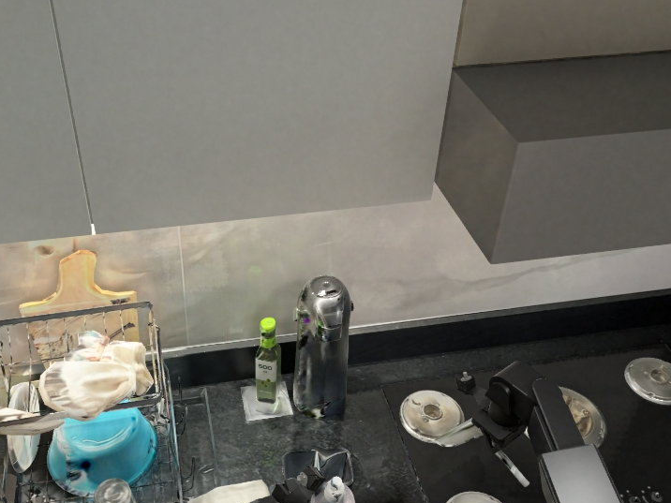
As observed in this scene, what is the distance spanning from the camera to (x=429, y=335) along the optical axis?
1.705 meters

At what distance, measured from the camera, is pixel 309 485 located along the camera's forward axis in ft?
3.564

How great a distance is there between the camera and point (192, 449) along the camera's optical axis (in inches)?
59.88

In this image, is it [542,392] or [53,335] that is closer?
[542,392]

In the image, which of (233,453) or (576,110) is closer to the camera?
(576,110)

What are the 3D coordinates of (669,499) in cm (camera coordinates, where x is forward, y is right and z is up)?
(148.5, 62.6, -46.7)

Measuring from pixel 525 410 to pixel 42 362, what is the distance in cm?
94.0

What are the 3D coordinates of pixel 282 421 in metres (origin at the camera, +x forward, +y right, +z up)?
(1.573, -0.110, -0.352)

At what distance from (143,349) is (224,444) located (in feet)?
1.014

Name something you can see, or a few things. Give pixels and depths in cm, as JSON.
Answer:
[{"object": "white scraper", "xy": [461, 437], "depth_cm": 143.4}, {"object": "black dish rack", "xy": [124, 307], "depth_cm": 136.8}]

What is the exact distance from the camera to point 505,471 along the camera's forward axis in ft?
4.951

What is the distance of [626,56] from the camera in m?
0.980

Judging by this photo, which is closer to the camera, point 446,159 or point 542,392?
point 446,159

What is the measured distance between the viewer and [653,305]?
181.4 centimetres

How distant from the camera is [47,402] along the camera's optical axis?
117.7cm

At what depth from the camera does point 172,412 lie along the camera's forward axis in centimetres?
143.4

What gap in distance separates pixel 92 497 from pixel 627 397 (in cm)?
112.0

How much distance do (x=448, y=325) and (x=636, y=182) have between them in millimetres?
859
